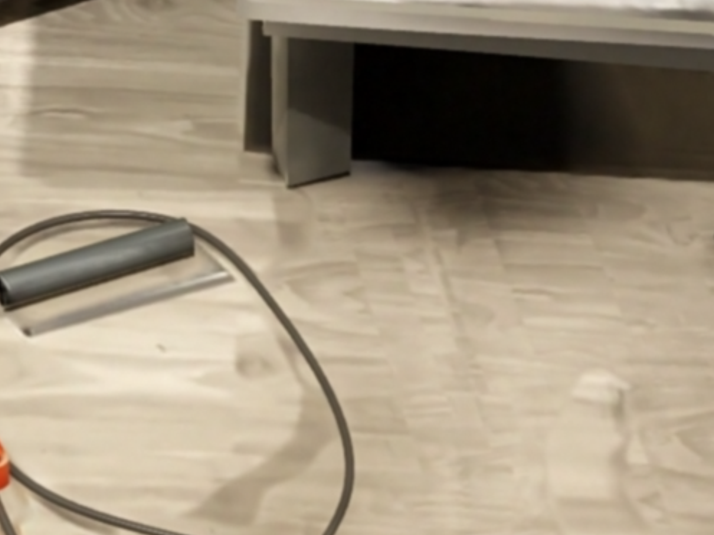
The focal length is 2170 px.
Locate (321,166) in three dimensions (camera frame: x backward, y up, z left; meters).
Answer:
(-1.970, 0.092, 0.032)

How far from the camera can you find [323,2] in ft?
5.662

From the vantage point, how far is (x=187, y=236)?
1893mm

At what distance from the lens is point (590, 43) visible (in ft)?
5.881

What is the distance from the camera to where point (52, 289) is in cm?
185.3

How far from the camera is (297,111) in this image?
191.0cm

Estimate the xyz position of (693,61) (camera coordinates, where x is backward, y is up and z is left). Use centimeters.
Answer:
(-180.7, 17.2, -27.9)

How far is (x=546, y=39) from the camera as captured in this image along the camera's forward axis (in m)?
1.789

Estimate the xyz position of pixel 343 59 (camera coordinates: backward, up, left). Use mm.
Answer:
(-1888, 181, 12)

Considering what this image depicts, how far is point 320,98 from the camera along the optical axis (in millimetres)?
1910

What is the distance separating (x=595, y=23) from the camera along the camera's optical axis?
68.73 inches

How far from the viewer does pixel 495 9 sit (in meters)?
1.733
